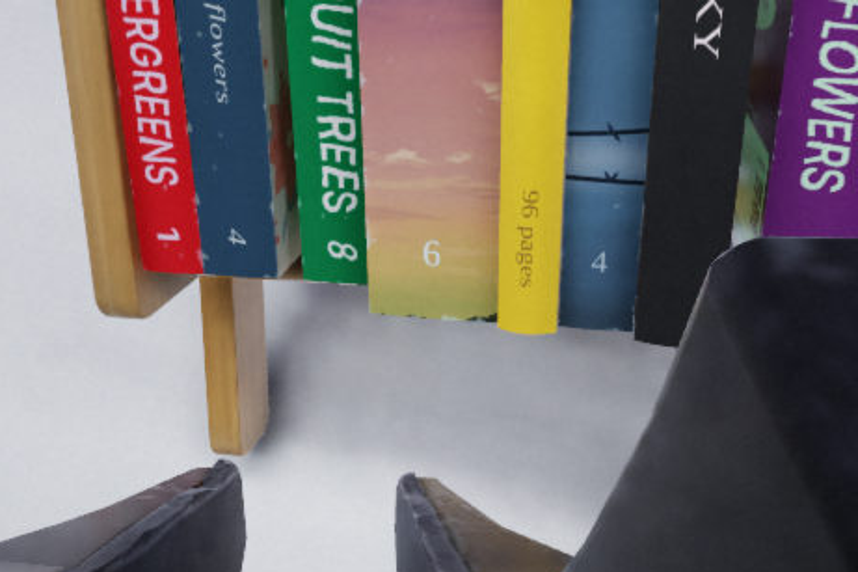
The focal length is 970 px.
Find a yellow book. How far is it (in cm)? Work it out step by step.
Pixel: (531, 258)
Endpoints: (500, 166), (565, 167)
Size in pixels = sqrt((565 - 500)**2 + (167 - 166)**2) = 65 px
Real size ~ 1.2 cm
Depth = focal length * real size / size in pixels = 970 * 1.2 / 65 = 17.9 cm
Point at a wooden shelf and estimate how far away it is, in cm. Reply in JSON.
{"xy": [123, 280], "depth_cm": 23.5}
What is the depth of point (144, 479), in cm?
34.0
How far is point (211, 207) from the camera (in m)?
0.226
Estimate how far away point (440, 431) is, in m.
0.328
